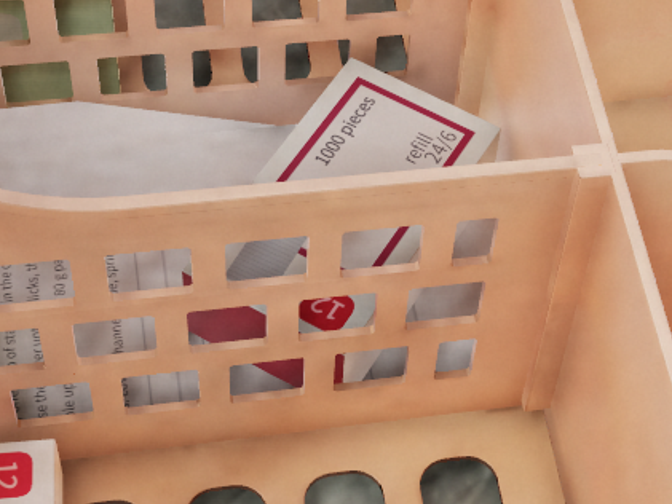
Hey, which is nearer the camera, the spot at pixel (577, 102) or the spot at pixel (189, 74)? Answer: spot at pixel (577, 102)
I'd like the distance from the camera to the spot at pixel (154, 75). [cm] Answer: 42.2
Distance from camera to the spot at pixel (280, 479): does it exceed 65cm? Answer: no
